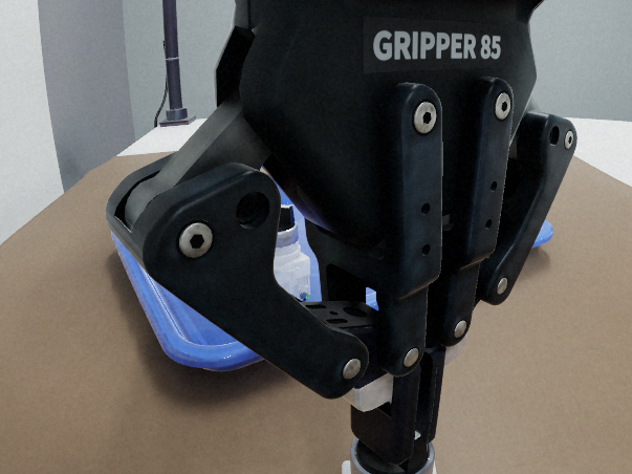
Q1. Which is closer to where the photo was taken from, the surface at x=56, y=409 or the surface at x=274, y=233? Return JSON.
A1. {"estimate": "surface at x=274, y=233"}

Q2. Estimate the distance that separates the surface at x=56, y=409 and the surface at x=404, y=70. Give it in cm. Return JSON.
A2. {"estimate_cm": 27.6}

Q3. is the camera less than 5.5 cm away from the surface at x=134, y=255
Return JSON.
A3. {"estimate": false}

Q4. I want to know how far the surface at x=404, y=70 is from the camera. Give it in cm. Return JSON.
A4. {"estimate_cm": 8.8}

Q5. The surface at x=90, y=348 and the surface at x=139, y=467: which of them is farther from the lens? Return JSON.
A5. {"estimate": "surface at x=90, y=348"}

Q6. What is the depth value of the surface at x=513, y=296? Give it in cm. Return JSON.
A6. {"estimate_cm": 35.2}

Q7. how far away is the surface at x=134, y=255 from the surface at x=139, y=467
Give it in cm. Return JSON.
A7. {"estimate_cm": 19.5}

